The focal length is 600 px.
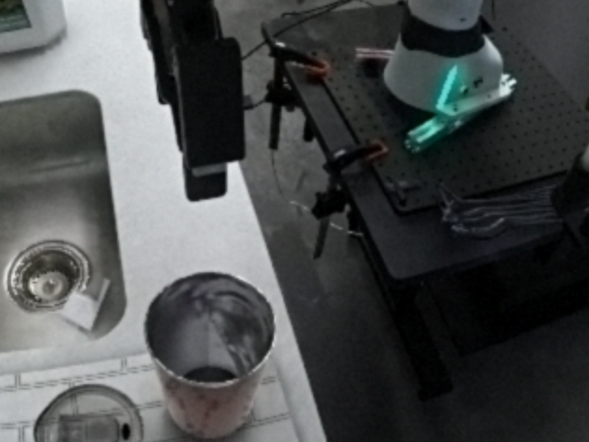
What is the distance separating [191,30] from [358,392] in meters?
1.329

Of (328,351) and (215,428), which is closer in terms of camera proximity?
(215,428)

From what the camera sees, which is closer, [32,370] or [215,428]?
[215,428]

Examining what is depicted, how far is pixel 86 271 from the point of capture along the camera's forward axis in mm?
759

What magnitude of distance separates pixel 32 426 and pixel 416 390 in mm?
1168

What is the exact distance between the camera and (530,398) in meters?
1.483

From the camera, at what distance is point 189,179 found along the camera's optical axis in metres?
0.305

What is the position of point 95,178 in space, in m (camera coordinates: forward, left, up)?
(0.855, 0.293, 0.062)

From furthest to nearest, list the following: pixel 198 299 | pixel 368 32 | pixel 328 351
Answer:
pixel 328 351
pixel 368 32
pixel 198 299

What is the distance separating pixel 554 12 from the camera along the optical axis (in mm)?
1250

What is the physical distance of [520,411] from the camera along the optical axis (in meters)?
1.459

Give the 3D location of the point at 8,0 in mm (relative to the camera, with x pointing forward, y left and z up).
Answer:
(720, 388, 303)

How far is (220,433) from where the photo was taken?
0.475 m

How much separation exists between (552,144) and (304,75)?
1.457 ft

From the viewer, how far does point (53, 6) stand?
0.775 m

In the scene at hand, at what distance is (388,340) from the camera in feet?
5.120

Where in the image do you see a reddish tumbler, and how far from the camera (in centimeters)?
[198,319], 46.0 centimeters

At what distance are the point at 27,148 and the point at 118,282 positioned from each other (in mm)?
259
